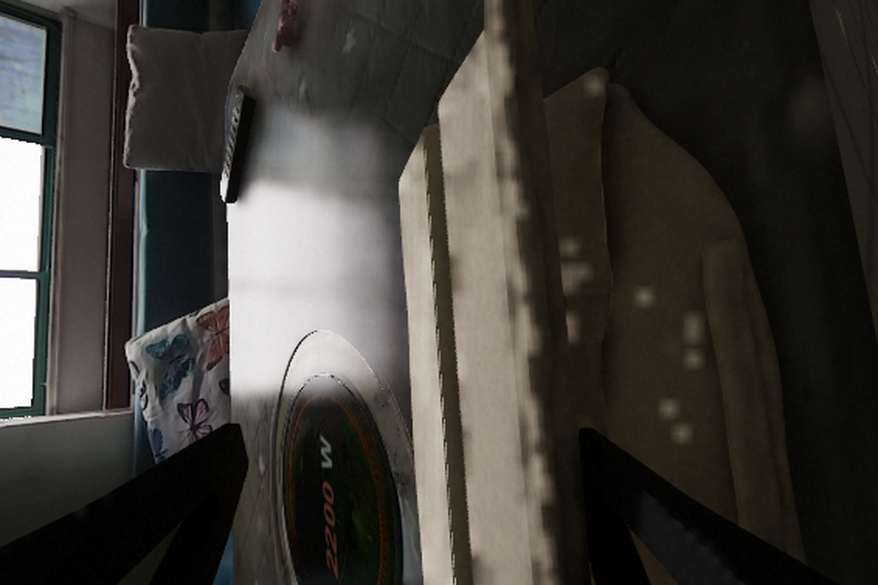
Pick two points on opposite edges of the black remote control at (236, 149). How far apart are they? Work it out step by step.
Physical size ≈ 15.4 cm
Endpoints: (227, 203), (248, 88)
Size in the image = √((248 - 227)² + (203 - 88)²) = 117 px
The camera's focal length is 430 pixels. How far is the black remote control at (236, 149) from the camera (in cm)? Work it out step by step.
Distance from the camera = focal length × physical size / size in the image = 430 × 15.4 / 117 = 56.6 cm
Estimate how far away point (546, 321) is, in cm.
9.0
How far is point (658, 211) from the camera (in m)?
0.14
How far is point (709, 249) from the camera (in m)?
0.13
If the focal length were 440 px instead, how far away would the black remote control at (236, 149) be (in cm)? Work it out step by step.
Distance from the camera = focal length × physical size / size in the image = 440 × 15.4 / 117 = 57.9 cm
